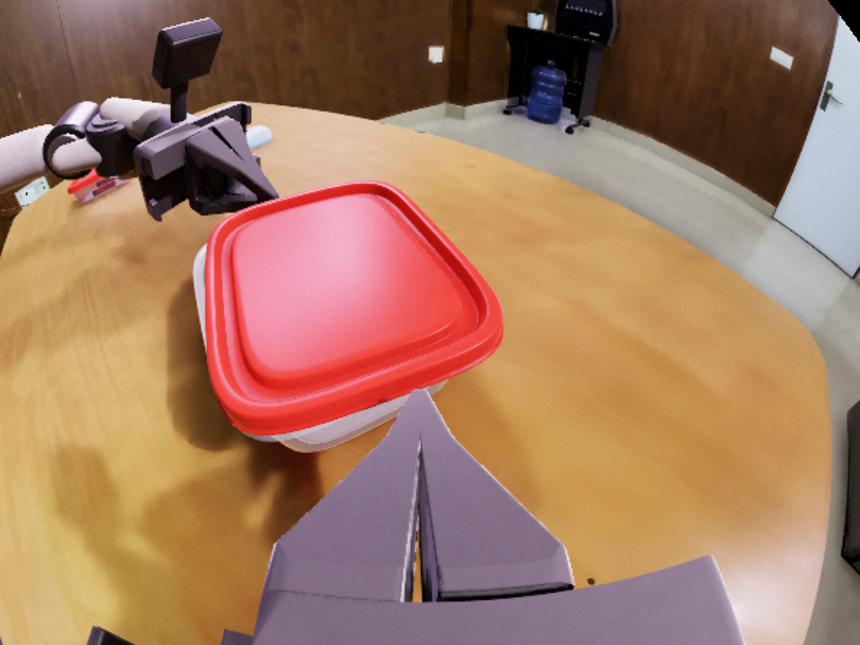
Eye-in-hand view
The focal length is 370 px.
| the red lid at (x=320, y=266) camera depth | 16.2 cm. |
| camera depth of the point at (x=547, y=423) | 17.3 cm. |
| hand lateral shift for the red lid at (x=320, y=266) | 4.5 cm to the left. |
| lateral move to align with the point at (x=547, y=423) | 6.4 cm to the right. |
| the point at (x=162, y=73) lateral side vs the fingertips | Left. |
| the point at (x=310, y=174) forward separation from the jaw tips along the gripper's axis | 31.2 cm. |
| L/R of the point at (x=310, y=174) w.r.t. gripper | Left. |
